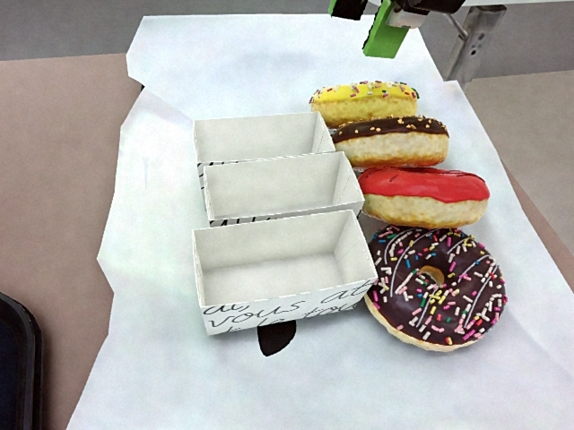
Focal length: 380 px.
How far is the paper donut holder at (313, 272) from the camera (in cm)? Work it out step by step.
Actual size ≈ 12.3 cm
Edge pixels: (196, 283), (369, 251)
Apparent size = sqrt((369 - 196)^2 + (283 - 251)^2) = 176 px
Depth = focal length * actual size / apparent size = 380 * 12.3 / 176 = 26.6 cm
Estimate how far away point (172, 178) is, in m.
0.334
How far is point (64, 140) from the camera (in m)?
0.384
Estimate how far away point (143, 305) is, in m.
0.239
